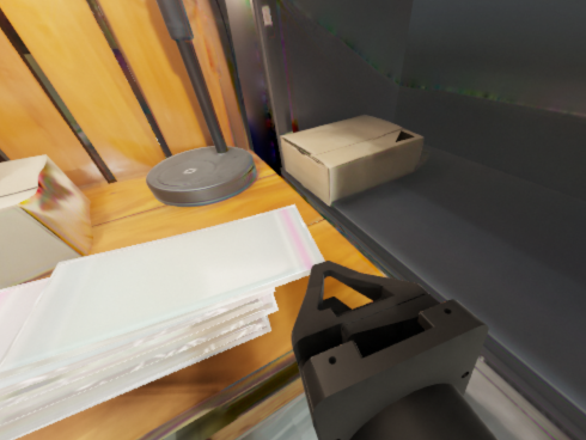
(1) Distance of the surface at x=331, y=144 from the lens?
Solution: 37.0 cm
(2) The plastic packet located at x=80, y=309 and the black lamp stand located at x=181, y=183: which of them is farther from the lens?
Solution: the black lamp stand
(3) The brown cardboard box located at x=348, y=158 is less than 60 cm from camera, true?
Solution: yes
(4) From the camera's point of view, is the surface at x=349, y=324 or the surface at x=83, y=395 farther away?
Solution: the surface at x=83, y=395
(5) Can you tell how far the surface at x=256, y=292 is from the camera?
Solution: 16.7 cm
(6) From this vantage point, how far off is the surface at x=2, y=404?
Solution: 15.3 cm
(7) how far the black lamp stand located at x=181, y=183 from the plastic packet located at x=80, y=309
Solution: 21.1 cm
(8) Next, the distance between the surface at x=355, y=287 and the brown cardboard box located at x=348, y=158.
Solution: 23.6 cm
